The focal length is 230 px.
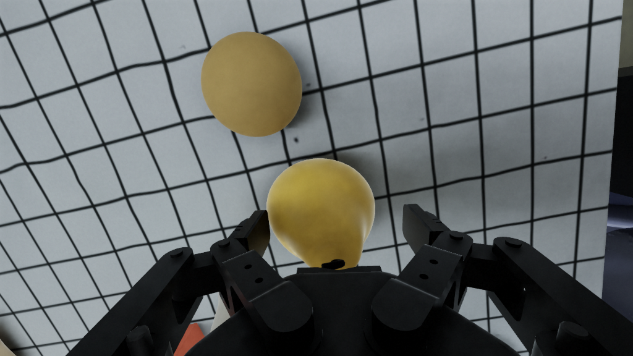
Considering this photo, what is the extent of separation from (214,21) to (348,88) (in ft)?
0.348

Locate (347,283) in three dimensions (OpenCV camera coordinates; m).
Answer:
(0.010, 0.035, 0.076)

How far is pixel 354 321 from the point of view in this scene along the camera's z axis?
6.2cm

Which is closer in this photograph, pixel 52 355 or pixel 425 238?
pixel 425 238

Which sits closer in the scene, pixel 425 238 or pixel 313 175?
pixel 425 238

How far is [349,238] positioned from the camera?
0.367ft

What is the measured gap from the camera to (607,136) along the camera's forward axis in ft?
0.555

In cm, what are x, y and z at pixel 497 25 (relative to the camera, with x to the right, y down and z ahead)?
(12.2, -10.3, 15.4)

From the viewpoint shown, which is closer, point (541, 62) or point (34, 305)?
point (541, 62)

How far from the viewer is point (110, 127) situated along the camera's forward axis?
18.4cm

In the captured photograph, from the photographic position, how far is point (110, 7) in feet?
0.529

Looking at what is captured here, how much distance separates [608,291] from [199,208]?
0.585 meters

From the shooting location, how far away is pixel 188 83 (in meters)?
0.171

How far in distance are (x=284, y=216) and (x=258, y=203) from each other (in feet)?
0.216

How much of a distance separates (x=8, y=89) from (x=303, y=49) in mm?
233

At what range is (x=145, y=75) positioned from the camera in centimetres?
17.2

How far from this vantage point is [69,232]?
0.692 ft
